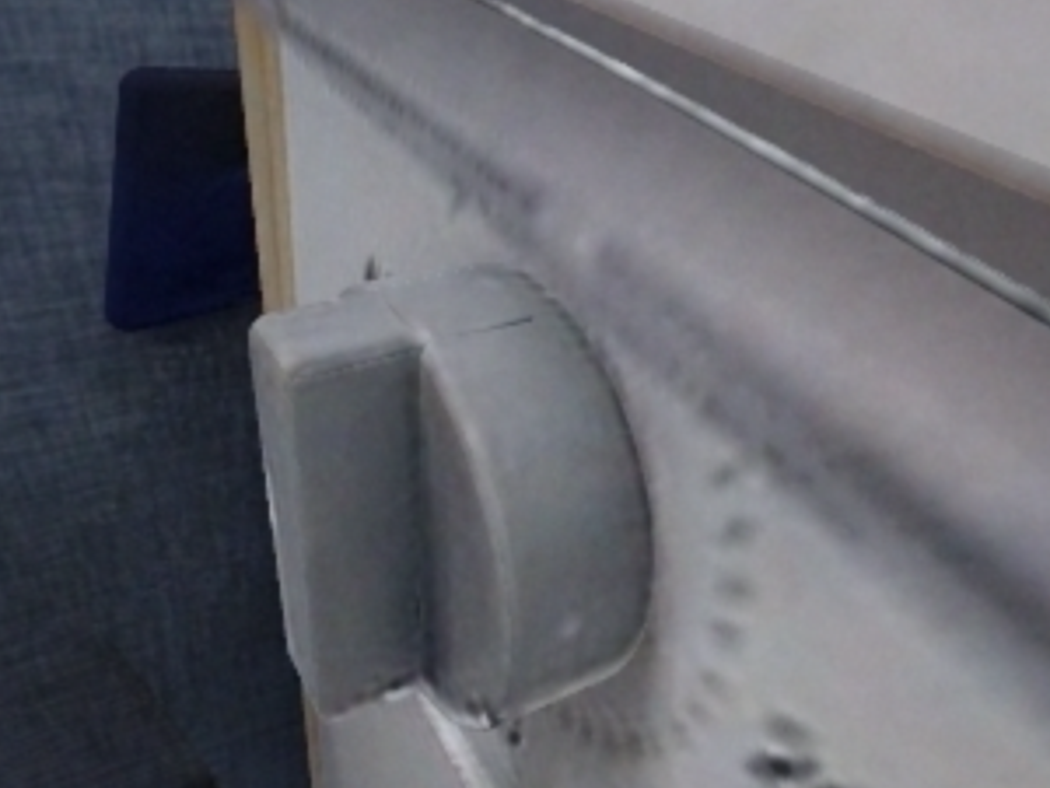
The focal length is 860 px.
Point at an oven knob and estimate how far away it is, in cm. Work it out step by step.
Location: (456, 558)
Opposite edges: (428, 270), (489, 731)
Size in pixels = sqrt((489 - 428)^2 + (731 - 270)^2) = 465 px
Real size: about 3.7 cm
Depth = focal length * real size / size in pixels = 860 * 3.7 / 465 = 6.8 cm
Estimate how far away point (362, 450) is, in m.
0.06
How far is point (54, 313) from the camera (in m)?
0.23
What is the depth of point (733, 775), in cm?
6.5
